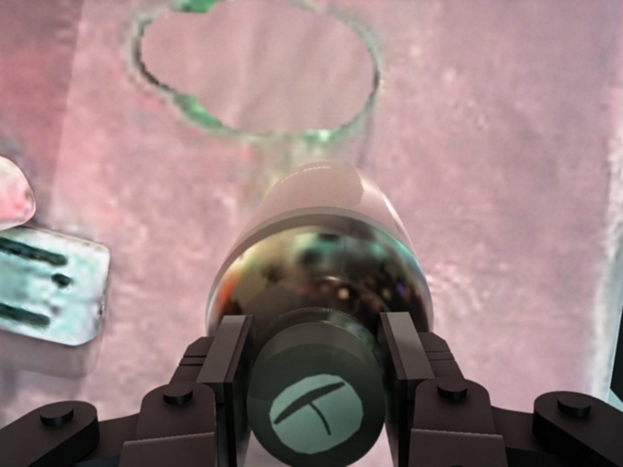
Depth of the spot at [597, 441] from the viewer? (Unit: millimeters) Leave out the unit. 94
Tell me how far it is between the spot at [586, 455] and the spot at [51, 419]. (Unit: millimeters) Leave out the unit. 80
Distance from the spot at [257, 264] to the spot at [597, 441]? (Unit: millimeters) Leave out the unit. 90
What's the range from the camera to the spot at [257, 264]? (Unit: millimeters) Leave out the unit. 162
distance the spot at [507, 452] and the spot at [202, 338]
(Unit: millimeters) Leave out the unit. 72
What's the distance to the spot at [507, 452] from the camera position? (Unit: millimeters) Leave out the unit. 102
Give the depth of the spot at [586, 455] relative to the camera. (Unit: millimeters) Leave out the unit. 93
